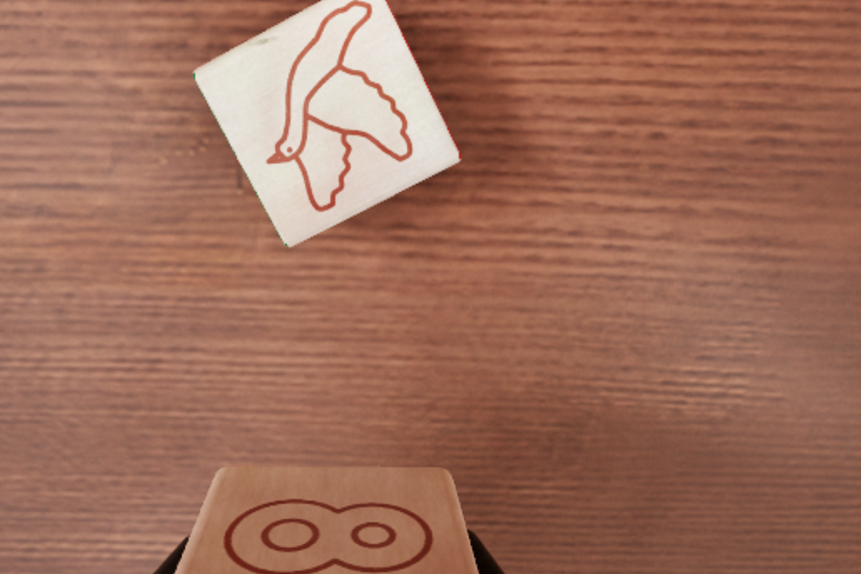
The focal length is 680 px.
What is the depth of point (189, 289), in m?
0.135
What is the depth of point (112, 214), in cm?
13.2
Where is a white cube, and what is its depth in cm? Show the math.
Location: (377, 124)
Opposite edges: (281, 21), (374, 205)
Size in the image = sqrt((374 - 281)^2 + (205 - 21)^2) = 206 px
Actual size: about 2.9 cm
Depth = focal length * actual size / size in the image = 680 * 2.9 / 206 = 9.6 cm
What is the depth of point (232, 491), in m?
0.078
